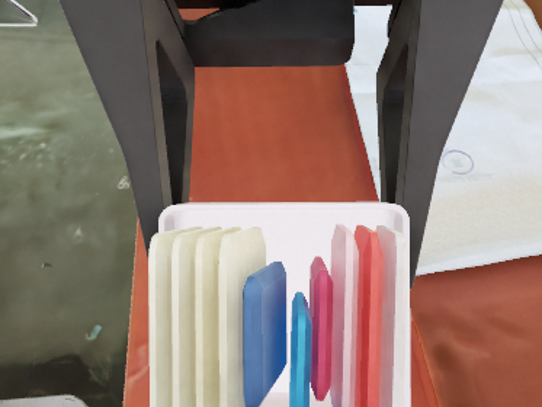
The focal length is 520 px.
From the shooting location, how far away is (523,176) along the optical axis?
0.397 meters

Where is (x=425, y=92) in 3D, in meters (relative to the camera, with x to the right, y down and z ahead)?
(0.034, -0.025, 0.114)

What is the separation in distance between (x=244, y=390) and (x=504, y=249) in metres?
0.287

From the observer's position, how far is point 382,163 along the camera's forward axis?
0.151m

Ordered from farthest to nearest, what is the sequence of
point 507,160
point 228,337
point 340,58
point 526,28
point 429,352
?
point 526,28 → point 507,160 → point 429,352 → point 340,58 → point 228,337

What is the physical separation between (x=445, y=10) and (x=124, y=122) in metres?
0.074

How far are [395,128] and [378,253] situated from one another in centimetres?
6.2

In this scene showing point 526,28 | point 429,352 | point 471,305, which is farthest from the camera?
point 526,28

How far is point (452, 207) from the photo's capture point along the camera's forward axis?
378mm

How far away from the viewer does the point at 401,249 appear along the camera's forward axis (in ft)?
0.337

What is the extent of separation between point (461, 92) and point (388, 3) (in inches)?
2.96

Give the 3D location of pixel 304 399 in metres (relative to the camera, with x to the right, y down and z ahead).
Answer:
(0.007, 0.039, 0.105)

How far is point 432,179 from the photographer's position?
0.389 feet

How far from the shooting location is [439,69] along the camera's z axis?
0.372ft

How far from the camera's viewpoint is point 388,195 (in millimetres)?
142

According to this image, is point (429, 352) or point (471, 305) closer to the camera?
point (429, 352)

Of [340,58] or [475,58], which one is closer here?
[475,58]

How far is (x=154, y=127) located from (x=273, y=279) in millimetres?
43

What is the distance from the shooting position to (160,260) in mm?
106

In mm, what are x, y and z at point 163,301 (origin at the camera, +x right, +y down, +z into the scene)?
(-22, 20, 106)

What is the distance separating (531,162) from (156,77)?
36.7 centimetres

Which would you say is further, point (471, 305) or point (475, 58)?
point (471, 305)

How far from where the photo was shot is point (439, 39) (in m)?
0.112
